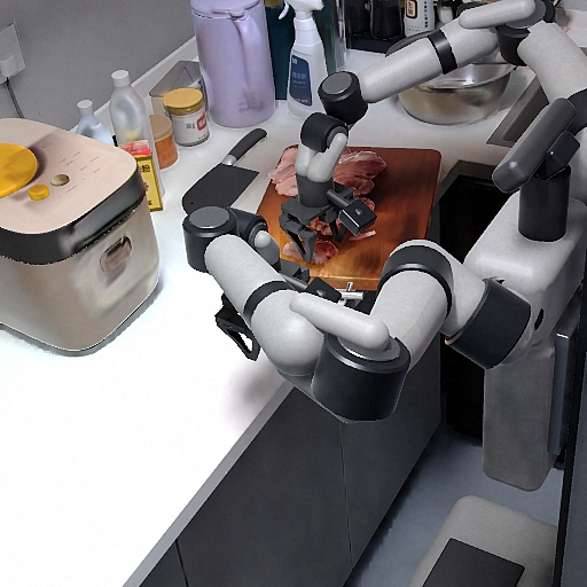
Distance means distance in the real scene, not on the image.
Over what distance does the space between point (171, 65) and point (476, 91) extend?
0.71 m

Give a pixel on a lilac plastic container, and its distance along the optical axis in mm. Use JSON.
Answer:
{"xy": [229, 53], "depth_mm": 1977}

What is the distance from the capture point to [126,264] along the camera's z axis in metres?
1.55

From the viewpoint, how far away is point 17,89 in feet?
6.25

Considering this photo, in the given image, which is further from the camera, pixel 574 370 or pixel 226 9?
pixel 226 9

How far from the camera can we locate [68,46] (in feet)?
6.55

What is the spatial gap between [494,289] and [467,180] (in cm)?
77.5

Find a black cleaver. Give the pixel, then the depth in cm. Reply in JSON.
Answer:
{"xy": [231, 188], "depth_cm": 190.3}

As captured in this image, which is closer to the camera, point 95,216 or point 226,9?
point 95,216

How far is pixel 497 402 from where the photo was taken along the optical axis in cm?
142.8

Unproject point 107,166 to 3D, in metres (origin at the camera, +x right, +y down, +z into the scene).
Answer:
(-0.275, -0.187, 1.538)

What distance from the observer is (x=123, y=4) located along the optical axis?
2.11 metres

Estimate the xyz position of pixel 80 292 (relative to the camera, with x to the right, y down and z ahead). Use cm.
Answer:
(-30.5, -0.1, 149.4)

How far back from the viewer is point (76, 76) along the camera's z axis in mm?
2038

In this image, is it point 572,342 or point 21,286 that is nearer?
point 572,342

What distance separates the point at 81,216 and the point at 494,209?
2.783 feet

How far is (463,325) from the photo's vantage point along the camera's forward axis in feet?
4.01

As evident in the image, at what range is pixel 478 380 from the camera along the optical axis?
224.7 cm

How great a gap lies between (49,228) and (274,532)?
0.63 meters
